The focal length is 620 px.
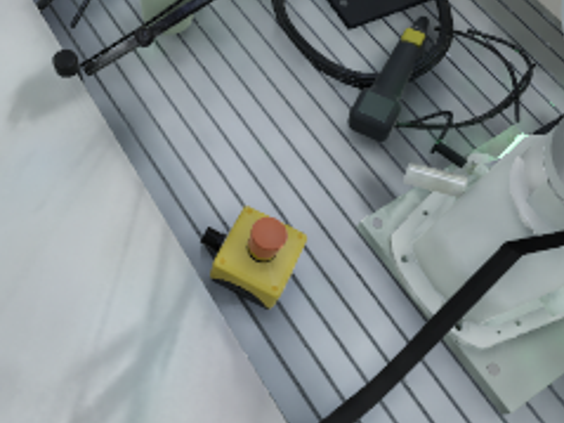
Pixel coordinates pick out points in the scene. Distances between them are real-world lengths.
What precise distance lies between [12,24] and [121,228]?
0.29m

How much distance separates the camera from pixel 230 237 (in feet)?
2.05

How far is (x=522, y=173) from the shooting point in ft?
2.02

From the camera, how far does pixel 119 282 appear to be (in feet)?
1.92

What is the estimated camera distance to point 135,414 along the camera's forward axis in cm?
54.8

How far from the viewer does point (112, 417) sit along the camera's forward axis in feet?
1.79

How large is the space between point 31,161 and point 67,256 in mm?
113

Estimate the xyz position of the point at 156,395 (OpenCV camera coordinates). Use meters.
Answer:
(-0.115, 0.163, 0.556)

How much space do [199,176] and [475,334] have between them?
1.051 feet

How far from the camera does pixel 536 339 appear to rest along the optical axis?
0.68 metres

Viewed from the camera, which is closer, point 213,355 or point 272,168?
point 213,355

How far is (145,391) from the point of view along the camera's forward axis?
556 millimetres

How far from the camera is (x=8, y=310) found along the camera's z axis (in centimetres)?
56.2

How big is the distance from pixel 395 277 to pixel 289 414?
0.599 ft

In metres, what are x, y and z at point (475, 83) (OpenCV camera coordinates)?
(0.227, -0.158, 0.810)

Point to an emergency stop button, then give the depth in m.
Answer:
(265,265), 0.617 m
